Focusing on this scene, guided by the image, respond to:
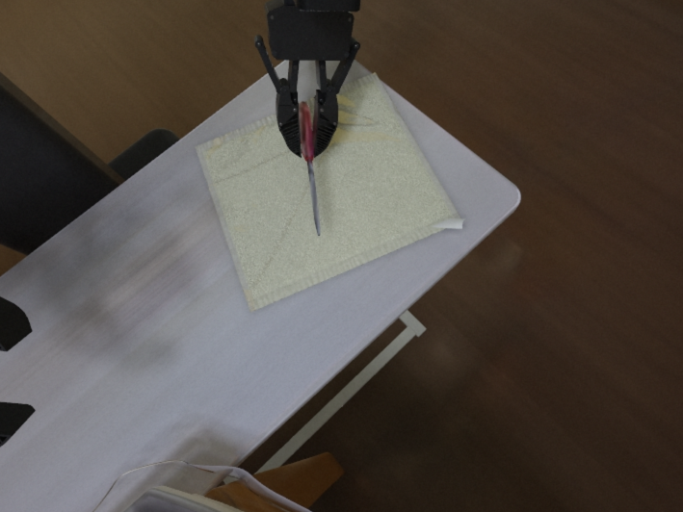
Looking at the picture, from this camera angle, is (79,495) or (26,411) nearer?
(26,411)

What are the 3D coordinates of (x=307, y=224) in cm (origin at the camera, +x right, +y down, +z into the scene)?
(-4.1, -3.8, 51.8)

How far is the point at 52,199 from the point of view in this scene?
0.608 meters

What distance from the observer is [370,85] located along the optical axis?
58.0 centimetres

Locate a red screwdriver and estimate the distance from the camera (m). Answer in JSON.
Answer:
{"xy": [308, 148], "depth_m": 0.487}

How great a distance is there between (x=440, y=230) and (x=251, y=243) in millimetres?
227

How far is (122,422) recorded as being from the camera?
46.4 cm

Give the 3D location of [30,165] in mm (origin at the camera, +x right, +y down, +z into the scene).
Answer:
(-406, -119, 550)

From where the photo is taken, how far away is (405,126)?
1.809 ft

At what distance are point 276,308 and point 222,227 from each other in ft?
0.423

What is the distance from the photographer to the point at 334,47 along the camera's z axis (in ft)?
1.347

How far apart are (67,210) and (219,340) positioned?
0.354 meters

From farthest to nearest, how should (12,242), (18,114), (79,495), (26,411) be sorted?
(12,242)
(18,114)
(79,495)
(26,411)

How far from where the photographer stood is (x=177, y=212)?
549 mm

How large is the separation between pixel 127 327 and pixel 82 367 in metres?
0.065

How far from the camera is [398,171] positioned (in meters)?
0.529

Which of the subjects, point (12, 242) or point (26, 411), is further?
point (12, 242)

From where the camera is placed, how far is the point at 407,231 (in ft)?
1.643
